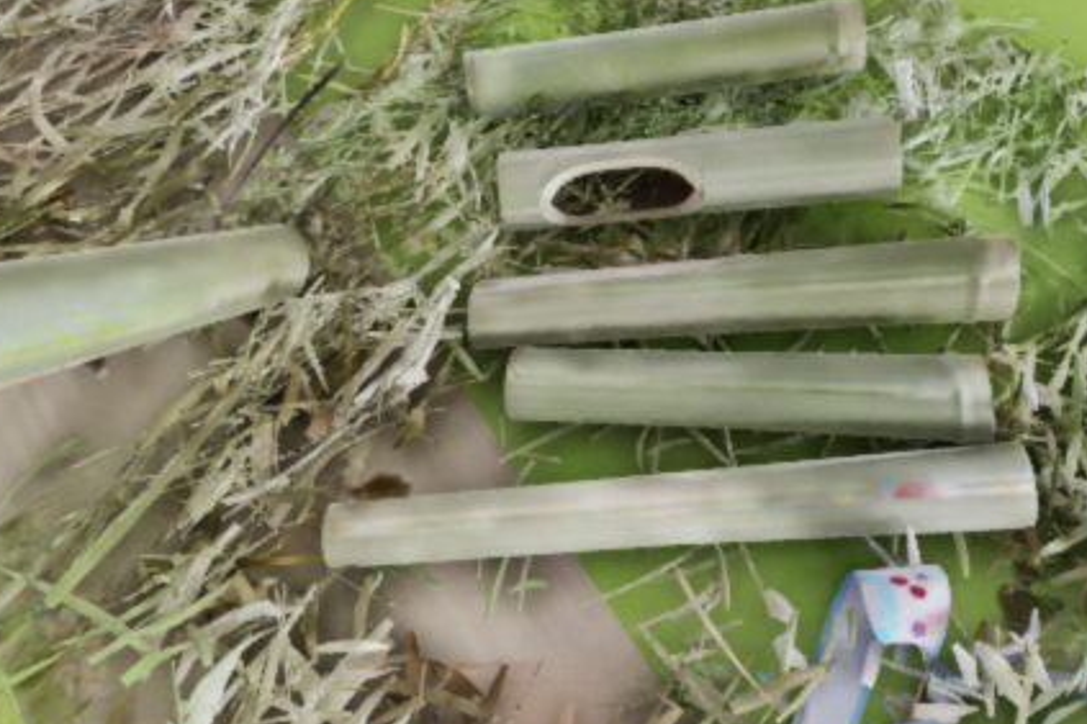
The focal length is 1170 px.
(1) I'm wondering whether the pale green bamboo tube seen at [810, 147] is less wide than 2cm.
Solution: Nope
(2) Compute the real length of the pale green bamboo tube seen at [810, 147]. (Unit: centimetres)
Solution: 16.9cm
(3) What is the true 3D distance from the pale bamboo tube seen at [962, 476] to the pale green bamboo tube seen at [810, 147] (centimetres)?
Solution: 14.5cm
